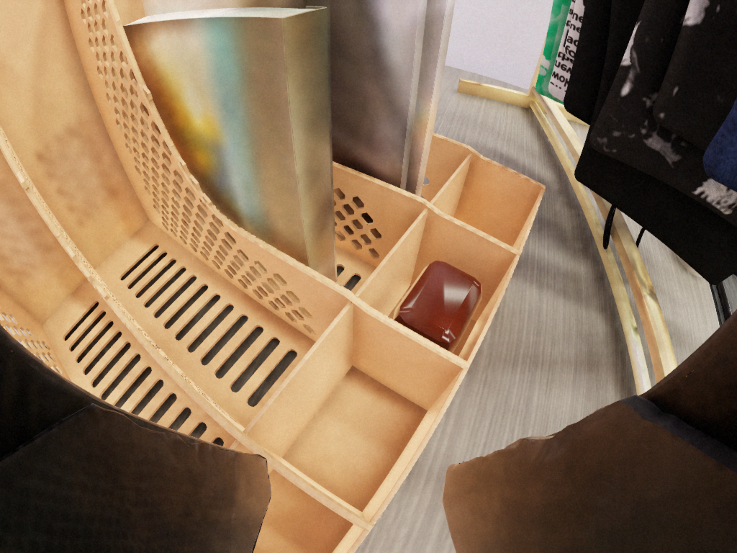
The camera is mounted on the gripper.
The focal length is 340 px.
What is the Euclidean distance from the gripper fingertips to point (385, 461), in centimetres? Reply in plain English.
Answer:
Straight-line range from the fingertips to point (385, 461): 14.2 cm.
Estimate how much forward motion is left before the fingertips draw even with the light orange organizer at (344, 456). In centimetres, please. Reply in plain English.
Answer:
Moving straight along its axis, the tool tip reaches the level of the light orange organizer at (344, 456) after 11.0 cm.
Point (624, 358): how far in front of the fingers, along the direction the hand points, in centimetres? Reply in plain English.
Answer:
Along the tool axis, point (624, 358) sits beyond the tool tip by 16.6 cm.
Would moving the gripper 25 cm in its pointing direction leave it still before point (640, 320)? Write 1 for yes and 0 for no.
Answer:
0
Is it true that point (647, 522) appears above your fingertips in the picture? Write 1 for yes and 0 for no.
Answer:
0.
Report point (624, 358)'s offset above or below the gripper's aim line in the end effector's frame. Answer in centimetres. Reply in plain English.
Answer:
In the end effector's frame, the vertical correction needed to align with point (624, 358) is 5.7 cm down.
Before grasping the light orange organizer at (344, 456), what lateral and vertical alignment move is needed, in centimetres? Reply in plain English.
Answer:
Getting the TCP in line with the light orange organizer at (344, 456) takes 1.4 cm to the left and 8.7 cm down.
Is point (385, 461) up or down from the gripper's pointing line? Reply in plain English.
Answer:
For pointing at point (385, 461), the required vertical shift in the gripper's frame is down.
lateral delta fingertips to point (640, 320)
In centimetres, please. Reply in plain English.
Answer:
The left/right gap between the gripper fingers and point (640, 320) measures 26.9 cm to the right.
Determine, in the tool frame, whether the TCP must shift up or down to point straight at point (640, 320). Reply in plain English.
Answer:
In the end effector's frame, the vertical direction toward point (640, 320) is down.
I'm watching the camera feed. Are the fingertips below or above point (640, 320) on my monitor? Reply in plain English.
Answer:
In the picture, the fingertips are below point (640, 320).
